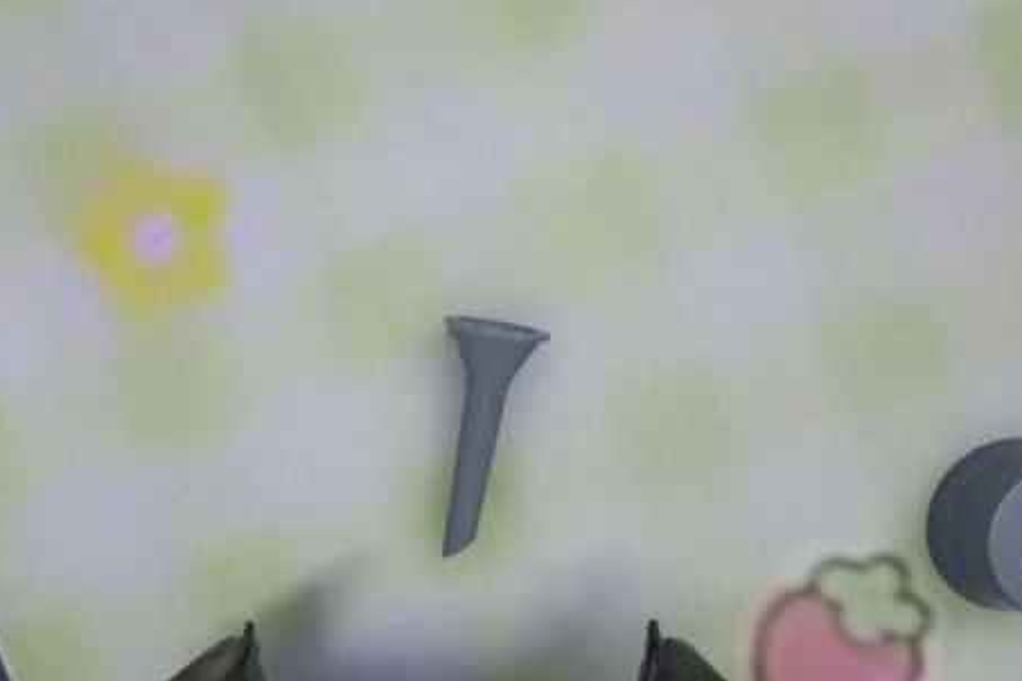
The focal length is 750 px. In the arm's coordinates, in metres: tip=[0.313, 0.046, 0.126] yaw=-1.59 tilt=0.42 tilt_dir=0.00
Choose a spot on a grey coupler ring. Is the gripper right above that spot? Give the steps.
Grey coupler ring: pixel (998, 513)
Spot straight below the gripper: (457, 547)
Gap right in the picture: about 0.101 m
Gap up in the picture: about 0.009 m
Picture right, in the arm's axes = (cos(yaw), sin(yaw)) = (cos(-1.59), sin(-1.59)) = (-0.019, -1.000)
Picture up, in the arm's axes = (-sin(yaw), cos(yaw)) = (1.000, -0.019)
Move = gap right * picture right + gap up * picture up = 0.101 * (-0.019, -1.000) + 0.009 * (1.000, -0.019) = (0.007, -0.101) m
Goal = tip + move = (0.313, 0.046) + (0.007, -0.101) = (0.320, -0.055) m
Length of the move = sqrt(0.007^2 + (-0.101)^2) = 0.101 m
Lined up (within 0.02 m)? 0.101 >= 0.02, so no
